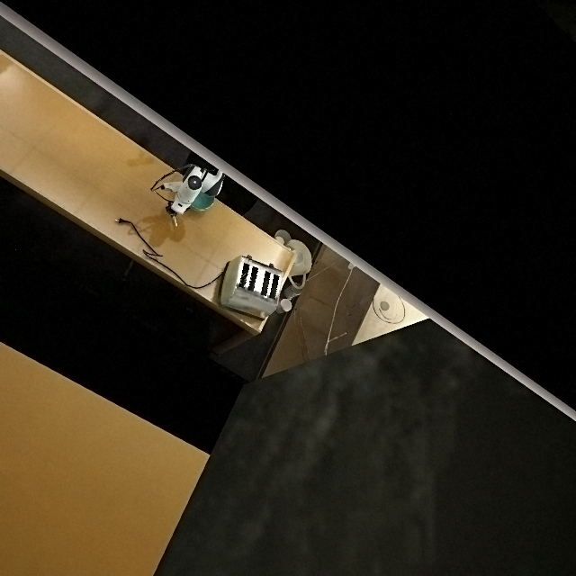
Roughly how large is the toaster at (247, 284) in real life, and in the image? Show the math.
Physical size ≈ 32.8 cm
Edges: (221, 276), (279, 296)
Size in pixels = √((279 - 221)² + (296 - 276)²) = 61 px
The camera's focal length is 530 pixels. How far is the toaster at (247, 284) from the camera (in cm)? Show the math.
Distance = focal length · physical size / size in pixels = 530 · 32.8 / 61 = 285.0 cm
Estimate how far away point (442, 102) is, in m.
1.256
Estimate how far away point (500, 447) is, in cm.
135.4
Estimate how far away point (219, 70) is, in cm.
97.3
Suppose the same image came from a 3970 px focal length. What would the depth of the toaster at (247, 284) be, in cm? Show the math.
Distance = focal length · physical size / size in pixels = 3970 · 32.8 / 61 = 2134.7 cm
